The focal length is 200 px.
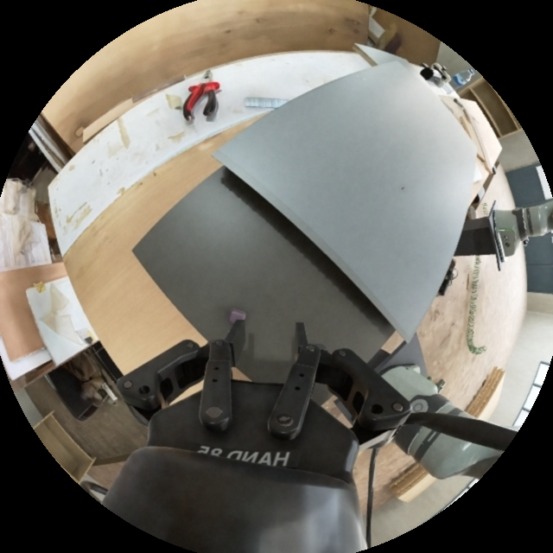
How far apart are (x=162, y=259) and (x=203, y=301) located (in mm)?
70

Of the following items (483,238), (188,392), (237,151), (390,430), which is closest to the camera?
(390,430)

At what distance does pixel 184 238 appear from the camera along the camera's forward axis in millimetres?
207

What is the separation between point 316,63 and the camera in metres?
0.285

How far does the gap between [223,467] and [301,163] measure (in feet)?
0.756

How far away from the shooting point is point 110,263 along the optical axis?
24.2 centimetres

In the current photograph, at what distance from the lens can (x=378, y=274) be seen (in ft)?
0.662

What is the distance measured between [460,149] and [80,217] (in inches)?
31.53

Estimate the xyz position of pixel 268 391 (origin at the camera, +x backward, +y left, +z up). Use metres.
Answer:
(-0.079, 0.004, -0.052)

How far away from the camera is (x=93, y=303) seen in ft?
0.778

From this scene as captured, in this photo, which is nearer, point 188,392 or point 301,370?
point 301,370

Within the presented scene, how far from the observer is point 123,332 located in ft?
0.819

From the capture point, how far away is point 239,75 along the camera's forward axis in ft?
0.850

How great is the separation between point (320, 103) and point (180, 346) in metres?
0.314

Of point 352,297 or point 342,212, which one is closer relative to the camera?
point 342,212

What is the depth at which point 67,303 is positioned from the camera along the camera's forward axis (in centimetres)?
51.2

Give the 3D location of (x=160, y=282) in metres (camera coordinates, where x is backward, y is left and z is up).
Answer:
(-0.203, 0.135, -0.007)

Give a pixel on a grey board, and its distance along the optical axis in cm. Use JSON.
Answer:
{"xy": [327, 175], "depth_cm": 19.2}

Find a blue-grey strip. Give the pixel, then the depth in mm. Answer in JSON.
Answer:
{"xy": [276, 104], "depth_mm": 273}
